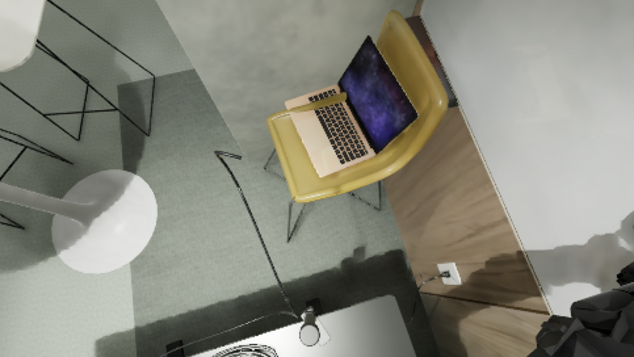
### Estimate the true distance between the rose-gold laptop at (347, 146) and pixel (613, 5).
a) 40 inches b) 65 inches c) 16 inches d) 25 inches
d

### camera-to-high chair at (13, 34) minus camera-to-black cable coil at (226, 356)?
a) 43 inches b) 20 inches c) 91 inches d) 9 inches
b

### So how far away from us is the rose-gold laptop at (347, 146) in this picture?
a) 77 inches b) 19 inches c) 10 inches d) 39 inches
d

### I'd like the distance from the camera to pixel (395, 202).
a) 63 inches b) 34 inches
a

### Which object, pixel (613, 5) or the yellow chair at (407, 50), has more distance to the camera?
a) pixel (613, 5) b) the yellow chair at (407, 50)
b

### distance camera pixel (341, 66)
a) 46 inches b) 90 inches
a

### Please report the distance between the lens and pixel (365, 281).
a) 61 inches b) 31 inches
a

